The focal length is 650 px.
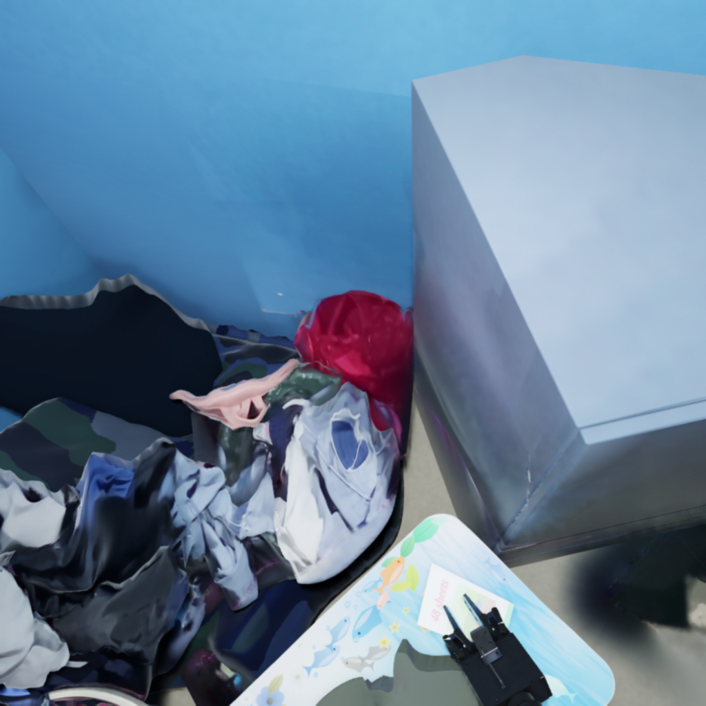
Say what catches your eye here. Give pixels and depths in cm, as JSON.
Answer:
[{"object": "light blue garment", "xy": [227, 540], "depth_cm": 136.0}, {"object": "dark grey clothing", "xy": [129, 604], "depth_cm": 110.3}, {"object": "red cloth", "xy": [365, 322], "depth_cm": 147.6}]

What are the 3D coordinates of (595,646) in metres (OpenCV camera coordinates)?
(0.579, 0.701, 1.554)

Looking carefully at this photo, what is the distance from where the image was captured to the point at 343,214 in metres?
1.224

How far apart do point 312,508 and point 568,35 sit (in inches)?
37.86

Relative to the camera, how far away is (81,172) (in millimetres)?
1338

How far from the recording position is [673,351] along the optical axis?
632 millimetres

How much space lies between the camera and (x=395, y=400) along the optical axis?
1442 millimetres

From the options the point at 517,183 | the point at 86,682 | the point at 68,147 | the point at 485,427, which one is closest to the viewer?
the point at 517,183

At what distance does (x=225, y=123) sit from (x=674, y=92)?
673 mm

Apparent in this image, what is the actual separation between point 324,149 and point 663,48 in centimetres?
51.8

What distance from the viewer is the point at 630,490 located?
892 millimetres

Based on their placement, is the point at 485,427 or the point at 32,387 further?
the point at 32,387

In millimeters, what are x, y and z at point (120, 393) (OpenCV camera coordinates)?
(-537, 93, 1507)

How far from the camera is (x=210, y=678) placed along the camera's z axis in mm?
1512

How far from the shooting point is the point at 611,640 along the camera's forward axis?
61.25 inches

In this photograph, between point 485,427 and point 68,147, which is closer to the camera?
point 485,427

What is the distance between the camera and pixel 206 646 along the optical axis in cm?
149.4

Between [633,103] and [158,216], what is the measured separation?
993 mm
